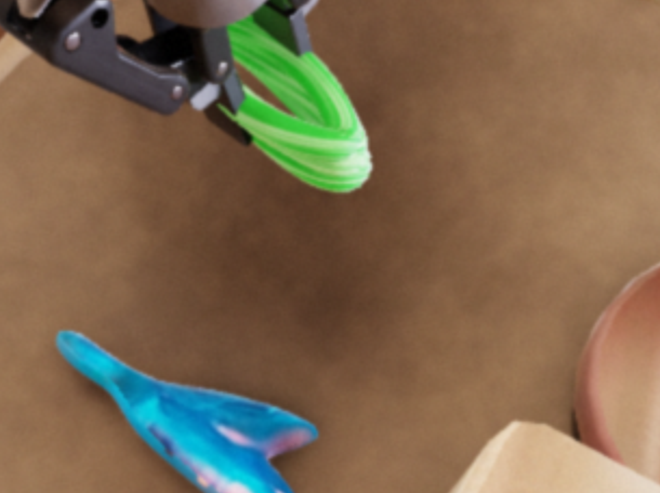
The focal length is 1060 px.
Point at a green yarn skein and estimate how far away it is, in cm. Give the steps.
Pixel: (327, 113)
Edge pixels: (255, 144), (328, 71)
Size in the image = √((328 − 255)² + (144 − 71)²) = 103 px
Physical size ≈ 3.6 cm
Distance = focal length × physical size ÷ size in the image = 1060 × 3.6 ÷ 103 = 37.0 cm
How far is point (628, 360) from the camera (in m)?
0.424
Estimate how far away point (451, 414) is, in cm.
45.8
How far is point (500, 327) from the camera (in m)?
0.472
